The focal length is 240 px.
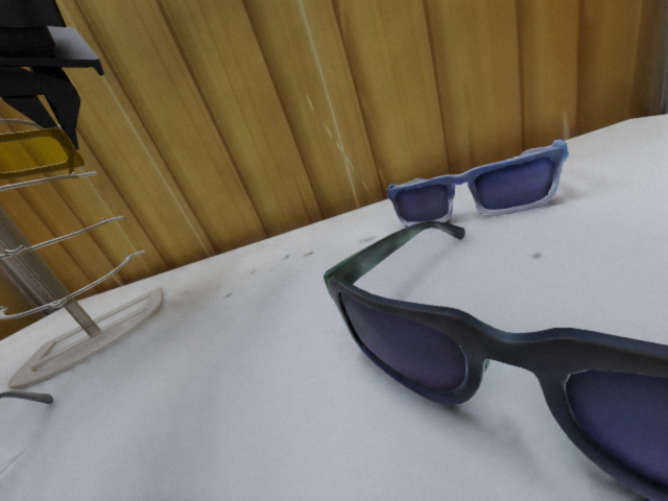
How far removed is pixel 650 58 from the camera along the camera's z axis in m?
0.334

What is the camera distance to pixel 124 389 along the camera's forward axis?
159 millimetres

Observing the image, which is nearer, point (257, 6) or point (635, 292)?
point (635, 292)

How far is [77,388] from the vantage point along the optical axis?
0.597 feet

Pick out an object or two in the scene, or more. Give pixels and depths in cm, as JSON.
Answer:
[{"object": "display rack", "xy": [43, 270], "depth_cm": 24.4}, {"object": "yellow glasses", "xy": [52, 143], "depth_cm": 23.4}, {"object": "blue framed sunglasses", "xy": [411, 200], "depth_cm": 24.5}, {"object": "green framed sunglasses", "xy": [631, 380], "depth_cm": 4.4}]

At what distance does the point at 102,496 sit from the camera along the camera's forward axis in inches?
3.80

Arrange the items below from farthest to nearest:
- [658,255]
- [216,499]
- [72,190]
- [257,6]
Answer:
[72,190] > [257,6] > [658,255] > [216,499]

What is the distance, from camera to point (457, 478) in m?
0.066

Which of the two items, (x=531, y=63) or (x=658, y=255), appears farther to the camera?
(x=531, y=63)

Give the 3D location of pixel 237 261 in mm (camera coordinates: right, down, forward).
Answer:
(-152, 17, 373)

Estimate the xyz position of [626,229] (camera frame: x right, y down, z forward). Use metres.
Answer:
(0.166, -0.012, 0.135)

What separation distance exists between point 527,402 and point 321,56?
1.454 ft

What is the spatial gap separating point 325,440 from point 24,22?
1.132 feet

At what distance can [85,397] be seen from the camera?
6.61 inches

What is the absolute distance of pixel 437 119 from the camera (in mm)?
376

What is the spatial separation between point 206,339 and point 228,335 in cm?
2.1

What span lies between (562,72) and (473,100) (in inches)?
4.88

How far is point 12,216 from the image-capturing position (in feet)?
1.588
